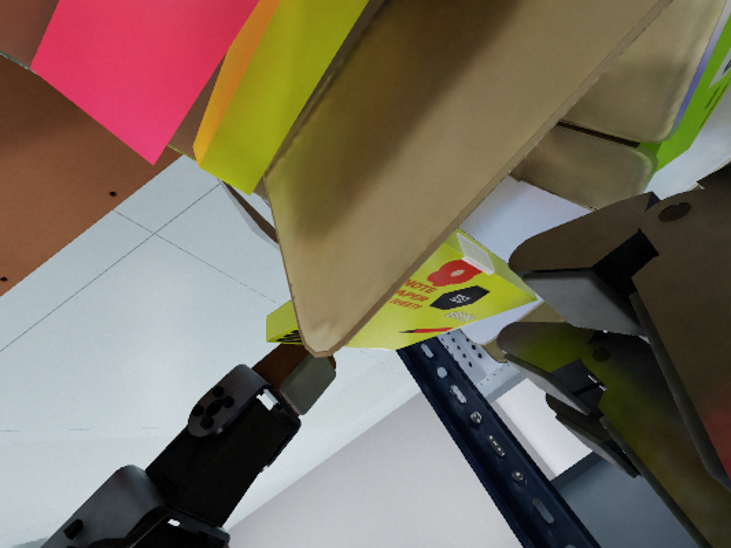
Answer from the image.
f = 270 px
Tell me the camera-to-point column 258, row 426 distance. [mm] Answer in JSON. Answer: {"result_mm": 106}
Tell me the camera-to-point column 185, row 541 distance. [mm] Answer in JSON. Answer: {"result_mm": 90}
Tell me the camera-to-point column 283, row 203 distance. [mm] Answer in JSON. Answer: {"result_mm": 81}
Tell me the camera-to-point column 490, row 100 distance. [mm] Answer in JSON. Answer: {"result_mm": 47}
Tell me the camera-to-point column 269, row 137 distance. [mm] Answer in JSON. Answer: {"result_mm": 75}
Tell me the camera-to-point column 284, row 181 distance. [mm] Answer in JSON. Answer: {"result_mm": 85}
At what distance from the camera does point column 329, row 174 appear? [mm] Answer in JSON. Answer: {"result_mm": 71}
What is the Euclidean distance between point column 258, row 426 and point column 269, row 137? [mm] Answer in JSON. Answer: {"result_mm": 102}
